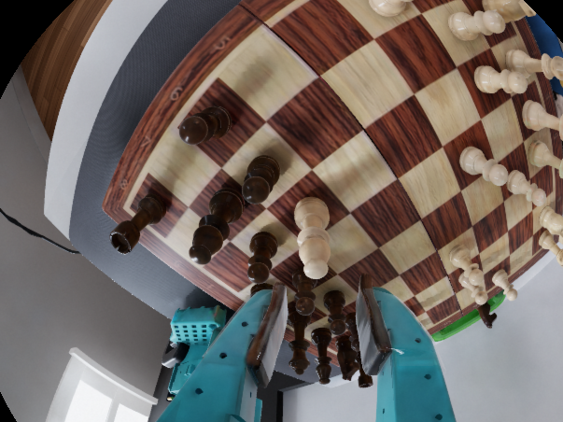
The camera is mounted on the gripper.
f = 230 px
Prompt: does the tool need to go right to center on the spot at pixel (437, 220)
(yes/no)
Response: Yes.

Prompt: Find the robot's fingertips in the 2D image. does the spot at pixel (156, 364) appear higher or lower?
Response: Lower.

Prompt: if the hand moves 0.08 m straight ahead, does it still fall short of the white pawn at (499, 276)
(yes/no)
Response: No.

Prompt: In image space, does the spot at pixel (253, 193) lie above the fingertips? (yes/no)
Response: Yes.

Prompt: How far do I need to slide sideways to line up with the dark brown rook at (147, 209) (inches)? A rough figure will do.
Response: Left: 4 in.

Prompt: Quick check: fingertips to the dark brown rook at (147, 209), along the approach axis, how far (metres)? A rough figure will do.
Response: 0.04 m.

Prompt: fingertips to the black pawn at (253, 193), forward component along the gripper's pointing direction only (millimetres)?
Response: 23 mm.

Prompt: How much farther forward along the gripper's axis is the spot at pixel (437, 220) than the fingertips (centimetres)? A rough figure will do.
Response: 5 cm.

